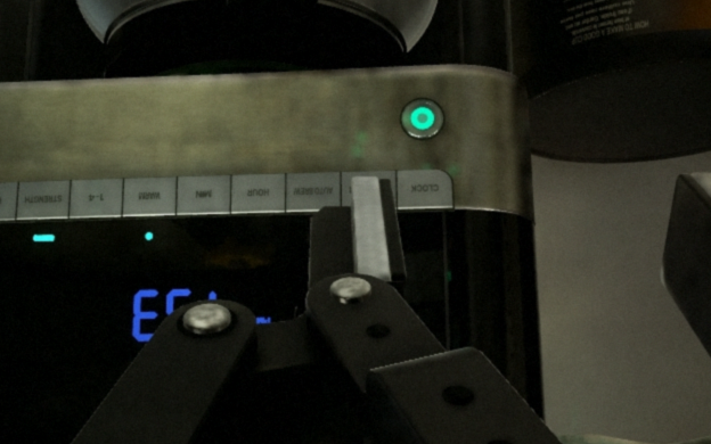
Give the depth of pixel x=271, y=405 relative to the camera.
Around 11.6 centimeters.
Give the depth of pixel x=588, y=91 relative to the camera.
Around 47.1 centimeters.
Give the depth of pixel x=113, y=207 relative to the camera.
Around 27.4 centimeters.
Give the depth of pixel x=211, y=0 relative to the camera.
Around 31.2 centimeters.
Give the depth of pixel x=596, y=315 relative to the camera.
Around 61.3 centimeters.
Give the depth of pixel x=408, y=317 relative to the camera.
Around 11.6 centimeters.
Checking: how far is pixel x=636, y=403 from my camera right now?
Around 60.5 centimeters.
